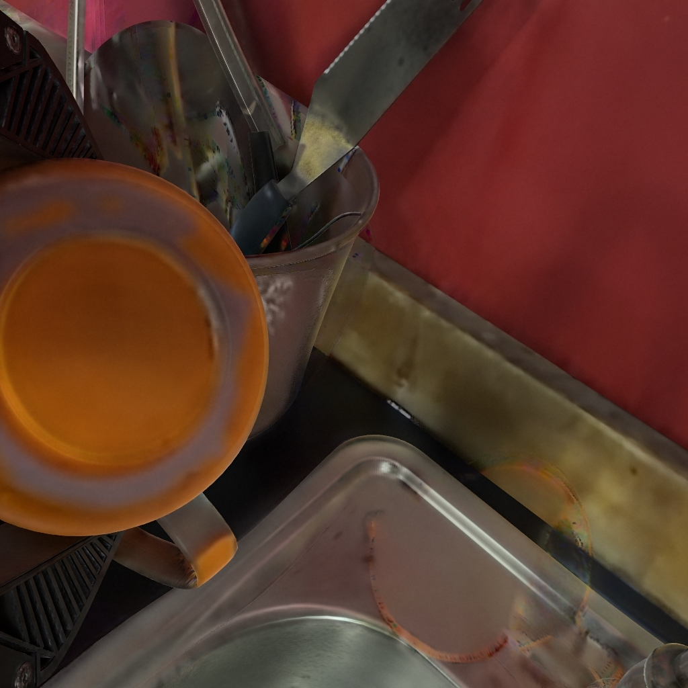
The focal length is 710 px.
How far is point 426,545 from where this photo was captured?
1.196 feet

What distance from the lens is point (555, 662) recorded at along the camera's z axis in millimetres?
332

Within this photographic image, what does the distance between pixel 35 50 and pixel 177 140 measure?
0.297m

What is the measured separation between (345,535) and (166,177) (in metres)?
0.241

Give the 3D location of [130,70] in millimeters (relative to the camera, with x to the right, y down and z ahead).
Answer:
(-122, -156, 402)

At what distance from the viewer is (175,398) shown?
161 mm

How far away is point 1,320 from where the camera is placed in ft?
0.453

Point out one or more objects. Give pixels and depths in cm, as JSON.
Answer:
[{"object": "metal spatula", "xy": [347, 119], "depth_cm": 35.5}]

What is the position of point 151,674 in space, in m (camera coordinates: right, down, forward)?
(-0.081, 0.139, 0.297)

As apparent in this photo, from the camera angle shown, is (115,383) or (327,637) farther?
(327,637)

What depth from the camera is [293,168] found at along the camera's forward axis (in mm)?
368

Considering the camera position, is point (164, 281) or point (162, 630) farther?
point (162, 630)

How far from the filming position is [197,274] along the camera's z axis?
0.537ft

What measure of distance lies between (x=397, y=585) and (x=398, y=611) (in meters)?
0.013

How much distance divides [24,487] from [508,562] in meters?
0.281

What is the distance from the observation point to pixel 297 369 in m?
0.372

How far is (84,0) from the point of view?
1.119 ft
